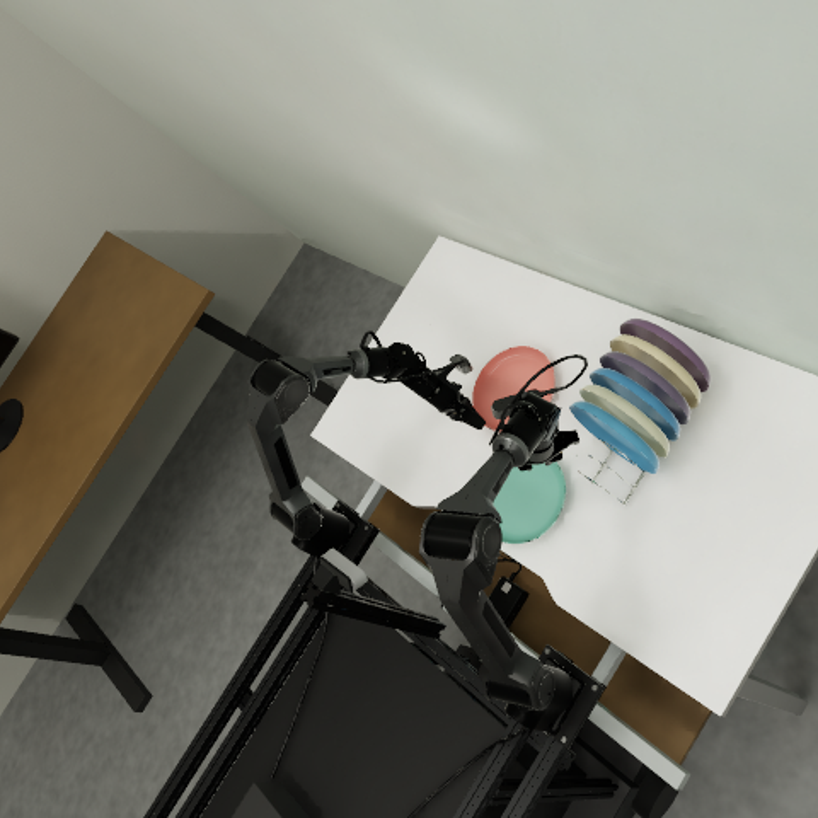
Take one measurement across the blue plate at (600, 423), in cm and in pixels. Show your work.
True span ≈ 18.7 cm
Edge pixels: (574, 402), (657, 468)
Span in the image = √((657 - 574)² + (468 - 402)²) = 106 px
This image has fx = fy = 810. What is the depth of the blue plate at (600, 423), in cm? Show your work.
Depth = focal length · true span / span in the image = 810 · 18.7 / 106 = 142.9 cm
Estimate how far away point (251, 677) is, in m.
1.671
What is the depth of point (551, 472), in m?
1.610
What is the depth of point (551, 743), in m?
1.302
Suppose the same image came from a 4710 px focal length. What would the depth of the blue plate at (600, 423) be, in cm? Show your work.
Depth = focal length · true span / span in the image = 4710 · 18.7 / 106 = 830.9 cm
